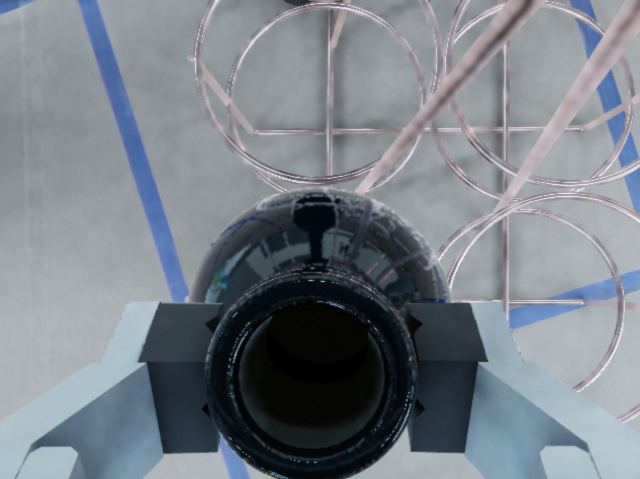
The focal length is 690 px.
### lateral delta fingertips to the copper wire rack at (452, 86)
It comes to 22 millimetres right.

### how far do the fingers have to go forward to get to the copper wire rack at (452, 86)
The copper wire rack at (452, 86) is 19 millimetres ahead.

